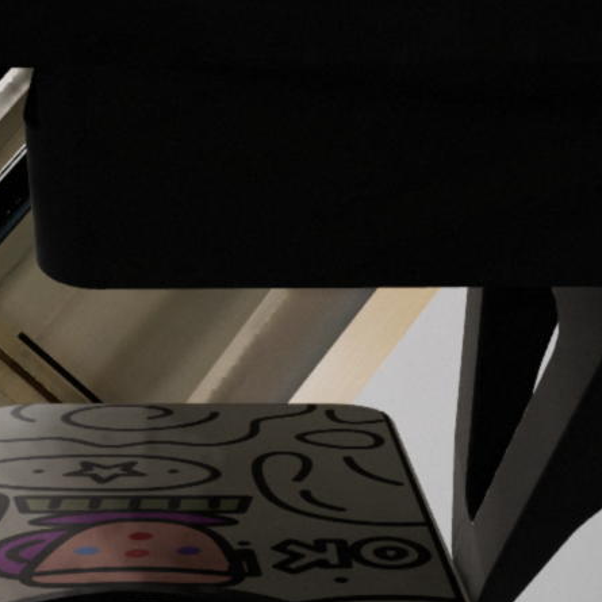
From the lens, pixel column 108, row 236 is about twelve centimetres away.
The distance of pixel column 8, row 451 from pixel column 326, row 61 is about fifteen centimetres.
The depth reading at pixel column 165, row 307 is one hundred eighty-eight centimetres.
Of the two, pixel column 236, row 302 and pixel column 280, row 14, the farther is pixel column 236, row 302.
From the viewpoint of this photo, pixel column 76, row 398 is one hundred eighty-one centimetres away.
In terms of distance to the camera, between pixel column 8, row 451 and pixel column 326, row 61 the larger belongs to pixel column 8, row 451.
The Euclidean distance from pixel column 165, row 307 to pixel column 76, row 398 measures seventeen centimetres.
